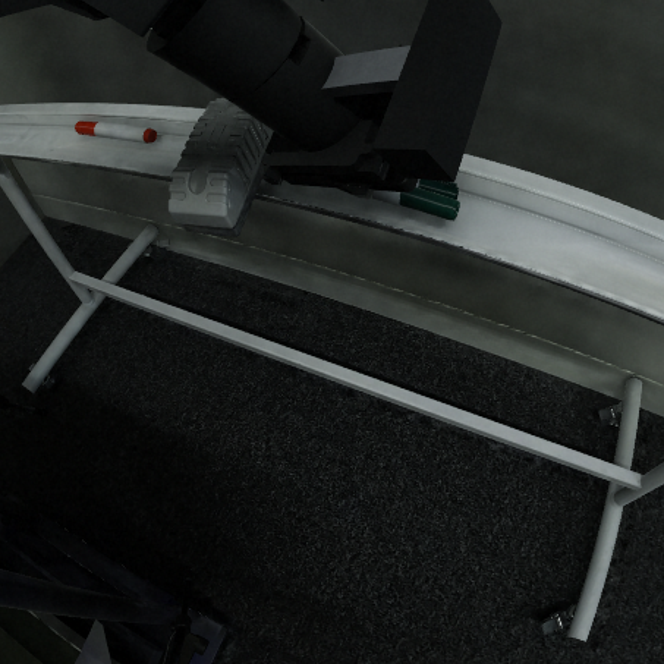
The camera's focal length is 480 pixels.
- Quick one: depth of the marker at 112,132? Round it. Tell me briefly.
- Its depth is about 48 cm.
- How far is point 22,594 from where the picture was taken? Round it. Tell me briefly.
- Roughly 33 cm.
- Please compute the straight-line distance between the marker at 112,132 and point 524,540. Round it. Tell me briefly.
- About 96 cm.
- Camera distance of point 610,425? Round it. Tell me briefly.
- About 94 cm.
- From where this photo was taken, how far away is point 524,540? Round it. Tell me briefly.
- 83 cm, roughly.
- Could you check which is nearer to the camera, point 359,79 or point 5,53? Tell me briefly.
- Point 359,79 is in front.
